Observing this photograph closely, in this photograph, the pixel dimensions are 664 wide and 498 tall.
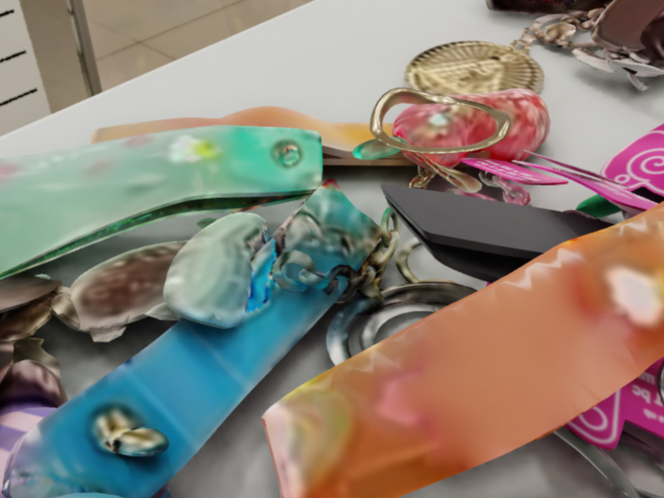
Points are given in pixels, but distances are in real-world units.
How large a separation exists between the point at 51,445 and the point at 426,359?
5.5 centimetres

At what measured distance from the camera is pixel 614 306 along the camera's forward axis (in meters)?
0.11

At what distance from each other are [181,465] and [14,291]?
2.64 inches

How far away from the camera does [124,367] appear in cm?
11.3

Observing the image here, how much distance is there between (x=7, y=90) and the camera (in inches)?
41.56

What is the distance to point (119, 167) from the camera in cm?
15.9

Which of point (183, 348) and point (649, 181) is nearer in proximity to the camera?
point (183, 348)

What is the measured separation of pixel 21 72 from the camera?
106.0cm

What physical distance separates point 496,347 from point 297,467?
0.04 m

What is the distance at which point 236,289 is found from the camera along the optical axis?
13.9cm

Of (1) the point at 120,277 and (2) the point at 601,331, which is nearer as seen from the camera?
(2) the point at 601,331

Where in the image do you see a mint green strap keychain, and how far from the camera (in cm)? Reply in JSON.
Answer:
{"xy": [40, 224], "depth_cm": 15.9}

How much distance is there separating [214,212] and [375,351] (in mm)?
60

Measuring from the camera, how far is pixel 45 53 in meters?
1.08

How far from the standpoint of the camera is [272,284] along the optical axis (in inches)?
5.79

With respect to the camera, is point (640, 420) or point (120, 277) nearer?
point (640, 420)

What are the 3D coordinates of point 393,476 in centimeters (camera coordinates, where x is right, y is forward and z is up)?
(0.9, 11.3, -3.5)

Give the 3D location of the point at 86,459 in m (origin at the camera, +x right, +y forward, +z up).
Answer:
(-0.032, 0.098, -0.027)
